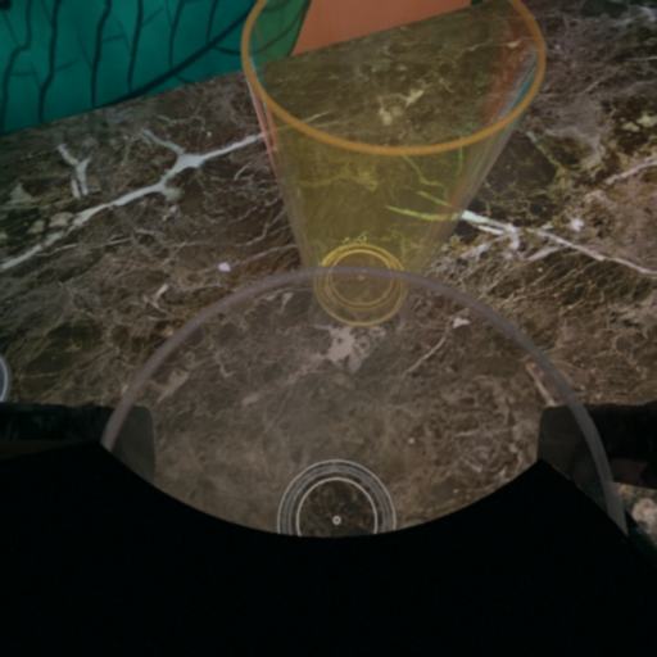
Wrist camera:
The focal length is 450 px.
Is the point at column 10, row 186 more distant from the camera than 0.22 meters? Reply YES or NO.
YES

